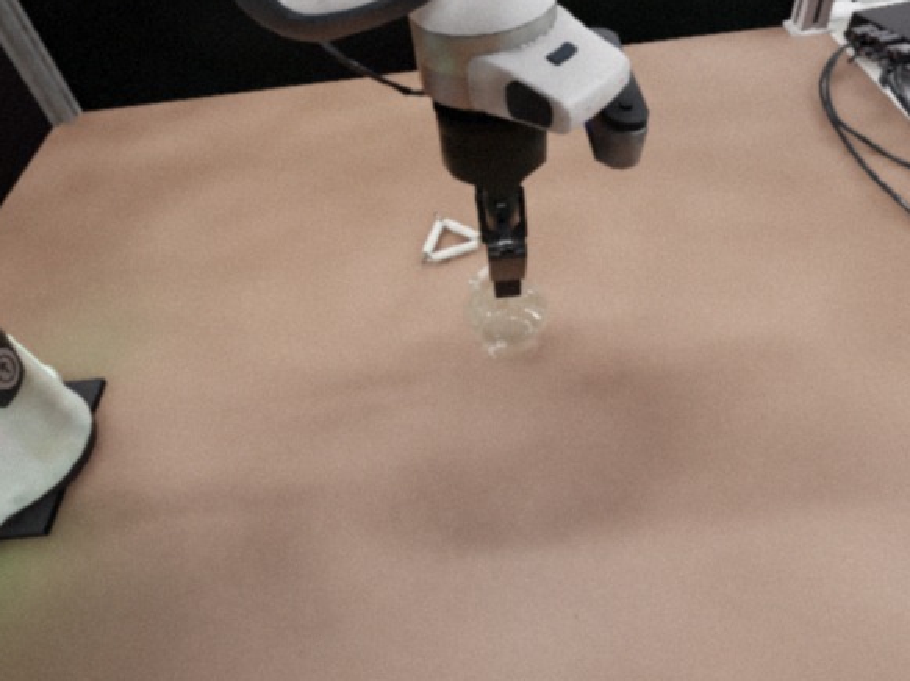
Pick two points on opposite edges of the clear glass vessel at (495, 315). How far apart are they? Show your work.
True size ≈ 7.6 cm
Edge pixels: (462, 305), (544, 330)
Size in the image = √((544 − 462)² + (330 − 305)²) = 86 px
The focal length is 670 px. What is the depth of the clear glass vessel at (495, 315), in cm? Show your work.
Depth = focal length × true size / size in the image = 670 × 7.6 / 86 = 59.2 cm
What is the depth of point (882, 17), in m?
0.93
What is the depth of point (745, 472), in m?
0.55
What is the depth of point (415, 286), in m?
0.74
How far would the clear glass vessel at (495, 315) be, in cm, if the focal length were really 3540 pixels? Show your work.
Depth = focal length × true size / size in the image = 3540 × 7.6 / 86 = 312.8 cm
